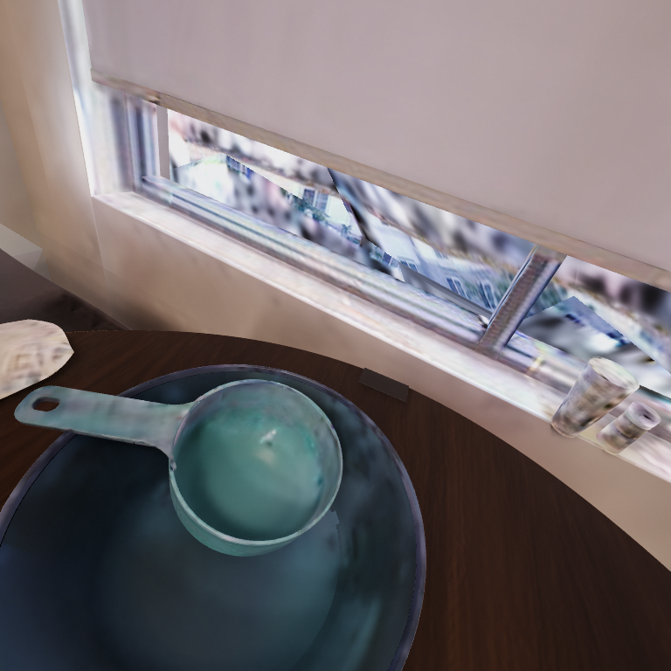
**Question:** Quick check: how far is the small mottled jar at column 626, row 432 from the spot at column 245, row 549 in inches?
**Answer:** 29.9 in

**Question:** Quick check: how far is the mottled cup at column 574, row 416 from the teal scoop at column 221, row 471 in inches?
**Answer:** 26.8 in

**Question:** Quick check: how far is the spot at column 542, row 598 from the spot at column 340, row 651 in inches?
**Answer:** 5.8 in

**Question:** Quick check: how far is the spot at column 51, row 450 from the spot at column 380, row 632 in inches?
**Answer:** 6.3 in

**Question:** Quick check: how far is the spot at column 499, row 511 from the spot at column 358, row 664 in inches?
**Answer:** 6.7 in

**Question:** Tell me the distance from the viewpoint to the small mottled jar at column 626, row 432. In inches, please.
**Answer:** 24.4 in

